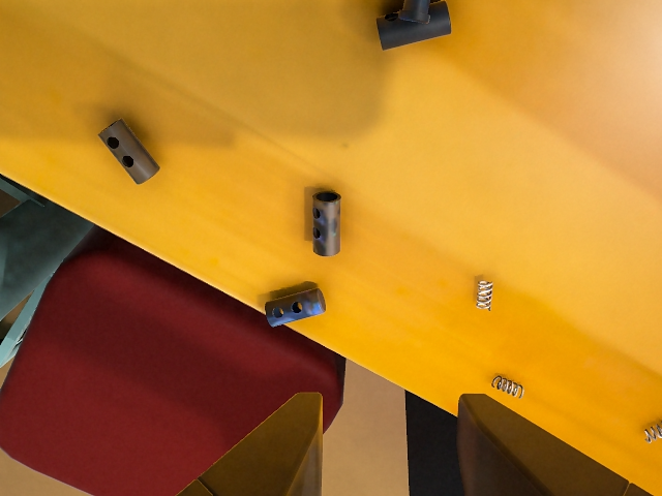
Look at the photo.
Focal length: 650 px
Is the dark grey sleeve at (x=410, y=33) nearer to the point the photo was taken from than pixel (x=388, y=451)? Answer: yep
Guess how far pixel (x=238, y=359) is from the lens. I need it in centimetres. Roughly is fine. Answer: 48 centimetres
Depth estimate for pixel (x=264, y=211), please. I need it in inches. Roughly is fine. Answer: 8 inches
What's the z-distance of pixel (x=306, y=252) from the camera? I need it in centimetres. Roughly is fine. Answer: 21 centimetres
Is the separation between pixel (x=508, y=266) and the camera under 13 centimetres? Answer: nope
